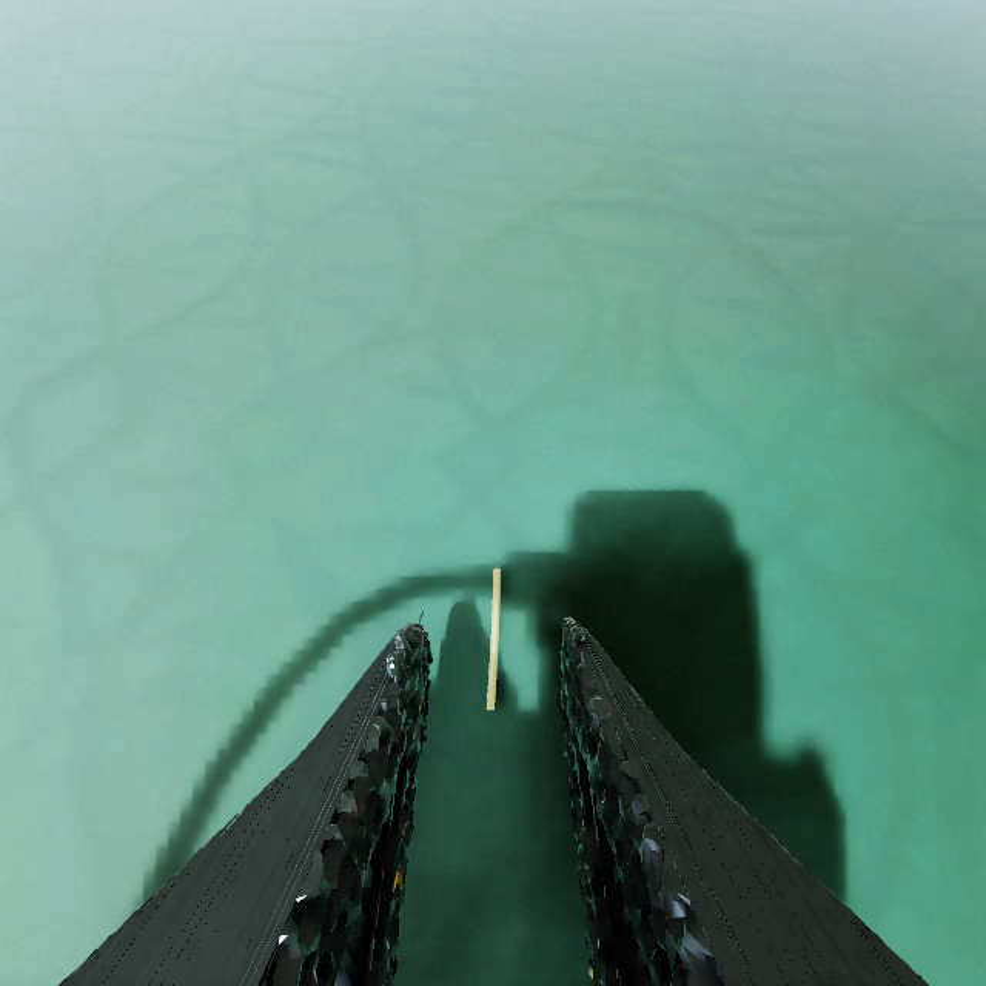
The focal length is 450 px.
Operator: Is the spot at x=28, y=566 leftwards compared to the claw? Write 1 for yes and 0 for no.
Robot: 1
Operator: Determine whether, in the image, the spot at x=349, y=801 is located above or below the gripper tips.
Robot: below
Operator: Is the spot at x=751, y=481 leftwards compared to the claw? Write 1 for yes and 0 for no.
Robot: 0
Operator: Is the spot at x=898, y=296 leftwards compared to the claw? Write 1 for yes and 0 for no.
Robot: 0
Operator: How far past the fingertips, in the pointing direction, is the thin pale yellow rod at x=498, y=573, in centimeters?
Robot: 2.9 centimeters
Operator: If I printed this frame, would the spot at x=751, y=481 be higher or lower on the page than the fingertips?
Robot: higher
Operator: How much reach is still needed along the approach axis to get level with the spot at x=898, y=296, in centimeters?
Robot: 11.4 centimeters
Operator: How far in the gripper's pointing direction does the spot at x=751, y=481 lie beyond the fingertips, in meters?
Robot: 0.054 meters
